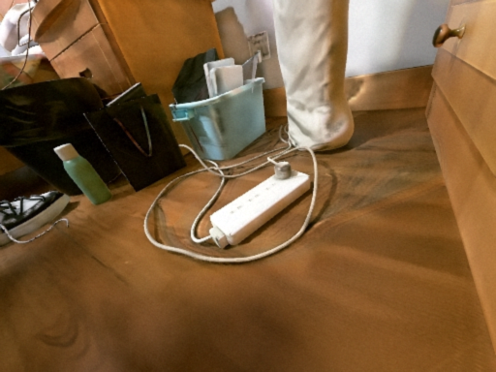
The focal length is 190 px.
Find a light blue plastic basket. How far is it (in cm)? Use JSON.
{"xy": [240, 121], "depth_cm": 58.6}
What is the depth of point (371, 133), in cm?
53.1
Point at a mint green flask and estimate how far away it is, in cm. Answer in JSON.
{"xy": [78, 167], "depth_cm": 47.2}
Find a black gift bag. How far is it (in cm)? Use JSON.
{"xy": [140, 134], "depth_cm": 50.5}
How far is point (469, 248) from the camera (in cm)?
21.7
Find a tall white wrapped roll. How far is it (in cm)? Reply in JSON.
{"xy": [313, 83], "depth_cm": 41.2}
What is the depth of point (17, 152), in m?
0.500
